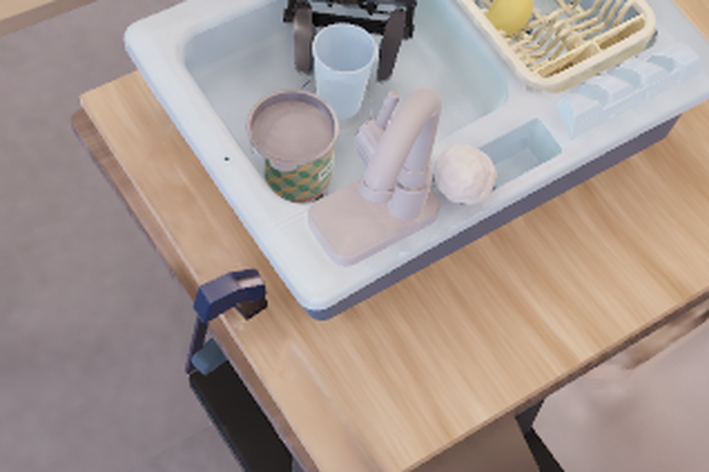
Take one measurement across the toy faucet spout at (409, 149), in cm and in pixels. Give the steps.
Actual span ~ 7.6 cm
Edge pixels: (383, 202), (437, 93)
Apparent span = sqrt((437 - 383)**2 + (202 - 93)**2) = 122 px
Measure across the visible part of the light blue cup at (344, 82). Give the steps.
Actual span ~ 7.5 cm
Edge pixels: (344, 24), (344, 120)
Apparent span = 120 - 24 = 96 px
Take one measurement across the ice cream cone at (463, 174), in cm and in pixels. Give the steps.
Actual span ~ 4.7 cm
Edge pixels: (435, 160), (492, 189)
Apparent span = sqrt((492 - 435)**2 + (189 - 160)**2) = 64 px
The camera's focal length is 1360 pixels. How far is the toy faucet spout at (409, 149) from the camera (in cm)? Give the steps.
Depth = focal length * actual span / apparent span = 1360 * 7.6 / 122 = 84.7 cm
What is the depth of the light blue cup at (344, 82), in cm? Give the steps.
Depth = focal length * actual span / apparent span = 1360 * 7.5 / 96 = 106.2 cm
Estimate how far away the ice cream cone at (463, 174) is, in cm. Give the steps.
Depth = focal length * actual span / apparent span = 1360 * 4.7 / 64 = 99.9 cm
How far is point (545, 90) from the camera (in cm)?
102.8
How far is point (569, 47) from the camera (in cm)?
108.2
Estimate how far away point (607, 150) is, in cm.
102.2
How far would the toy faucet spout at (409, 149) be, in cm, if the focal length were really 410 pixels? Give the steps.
Depth = focal length * actual span / apparent span = 410 * 7.6 / 122 = 25.5 cm
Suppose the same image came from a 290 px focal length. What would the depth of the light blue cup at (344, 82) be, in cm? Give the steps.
Depth = focal length * actual span / apparent span = 290 * 7.5 / 96 = 22.7 cm
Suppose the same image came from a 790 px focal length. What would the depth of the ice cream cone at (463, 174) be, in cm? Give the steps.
Depth = focal length * actual span / apparent span = 790 * 4.7 / 64 = 58.0 cm
